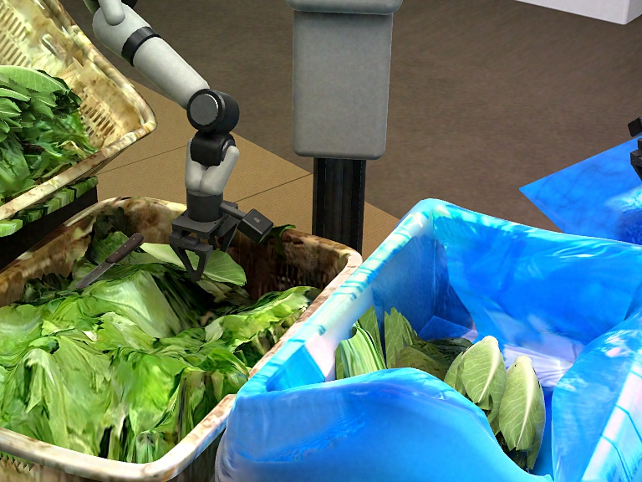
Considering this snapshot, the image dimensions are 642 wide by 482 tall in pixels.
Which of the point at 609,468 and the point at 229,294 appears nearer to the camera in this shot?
the point at 609,468

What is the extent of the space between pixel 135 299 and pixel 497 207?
1735 mm

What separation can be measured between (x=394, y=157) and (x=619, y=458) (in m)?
2.347

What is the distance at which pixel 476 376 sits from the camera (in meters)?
1.561

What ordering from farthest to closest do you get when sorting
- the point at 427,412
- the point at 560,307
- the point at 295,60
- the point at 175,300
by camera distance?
the point at 295,60 > the point at 175,300 > the point at 560,307 > the point at 427,412

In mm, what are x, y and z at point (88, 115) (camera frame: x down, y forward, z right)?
(-232, 2124, -430)

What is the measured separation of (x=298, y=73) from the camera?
1.995 metres

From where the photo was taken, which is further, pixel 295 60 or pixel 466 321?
pixel 295 60

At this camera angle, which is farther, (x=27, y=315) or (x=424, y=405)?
(x=27, y=315)

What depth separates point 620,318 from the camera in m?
1.667

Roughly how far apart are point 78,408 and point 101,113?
69.9cm

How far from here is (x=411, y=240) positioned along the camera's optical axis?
1.761 meters

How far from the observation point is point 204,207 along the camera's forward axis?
5.722ft

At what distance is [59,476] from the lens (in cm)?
142.2

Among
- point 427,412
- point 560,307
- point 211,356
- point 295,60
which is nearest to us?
point 427,412

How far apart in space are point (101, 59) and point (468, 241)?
76.4cm

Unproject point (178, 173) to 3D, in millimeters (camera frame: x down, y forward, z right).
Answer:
(-202, 3458, -429)

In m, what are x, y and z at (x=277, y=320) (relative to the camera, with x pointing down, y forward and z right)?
(0.121, 1.754, -0.066)

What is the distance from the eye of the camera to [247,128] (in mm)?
3776

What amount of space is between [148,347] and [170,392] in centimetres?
15.3

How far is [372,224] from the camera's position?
321.1 cm

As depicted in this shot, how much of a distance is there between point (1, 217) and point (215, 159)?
12.78 inches

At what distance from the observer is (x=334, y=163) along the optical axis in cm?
221.6
